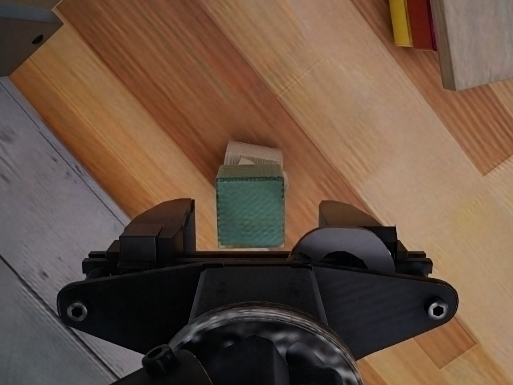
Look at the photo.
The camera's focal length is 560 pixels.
How do I get my jaws over to the red block at column 423, row 16? Need all three directions. No need to be exact. Tell me briefly.
7 cm right, 8 cm up and 6 cm forward, gripper frame.

How do I get my jaws over to the point at column 56, row 106? Need all three directions. No need to be exact. Tell me briefly.
11 cm left, 3 cm up and 11 cm forward, gripper frame.

How do I get my jaws over to the point at column 89, row 162? Need all three directions. No need to be exact. Tell me briefly.
9 cm left, 0 cm up and 11 cm forward, gripper frame.

